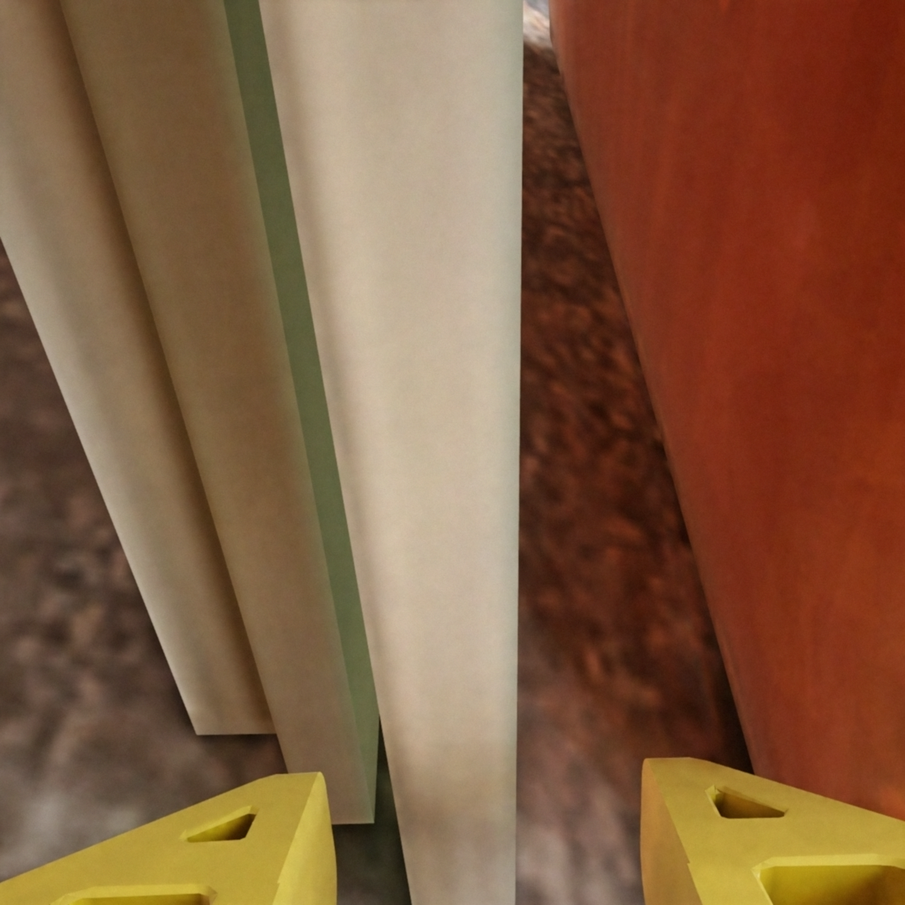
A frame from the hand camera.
| gripper lateral delta to the surface at 808,153 (cm) | 3.2 right |
| gripper-frame offset to the surface at 772,413 (cm) | 3.5 right, 1.8 up, 4.4 forward |
| the surface at 808,153 depth (from camera) (cm) | 10.0 |
